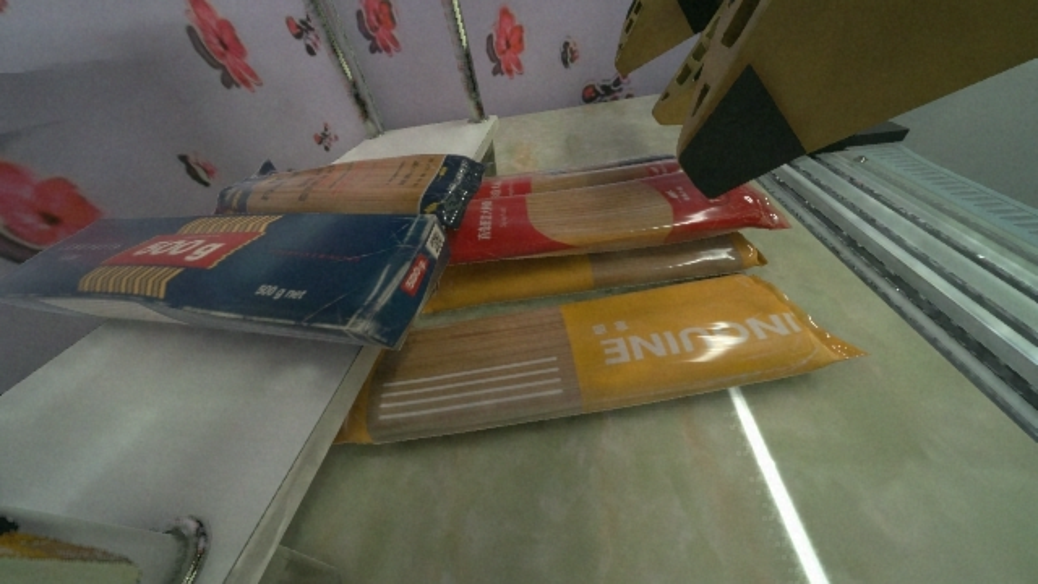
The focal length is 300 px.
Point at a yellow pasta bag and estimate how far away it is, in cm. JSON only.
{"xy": [501, 382], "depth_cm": 17.8}
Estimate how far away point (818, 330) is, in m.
0.18
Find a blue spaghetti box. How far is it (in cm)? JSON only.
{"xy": [372, 281], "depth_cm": 12.9}
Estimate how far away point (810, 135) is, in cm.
6.4
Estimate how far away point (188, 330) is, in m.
0.17
